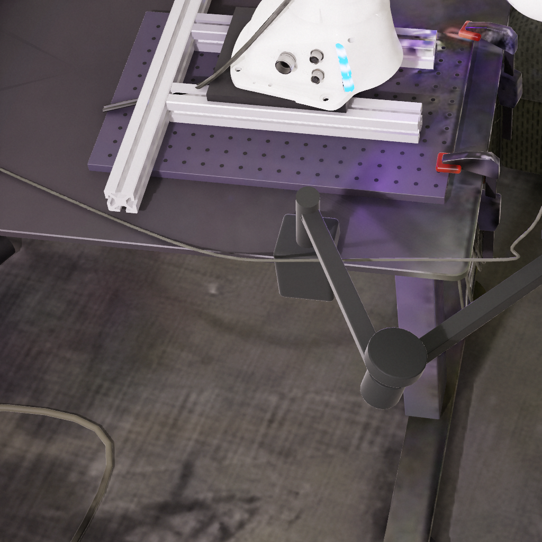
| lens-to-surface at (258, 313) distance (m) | 2.78 |
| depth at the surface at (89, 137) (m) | 2.03 |
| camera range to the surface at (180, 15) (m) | 2.10 |
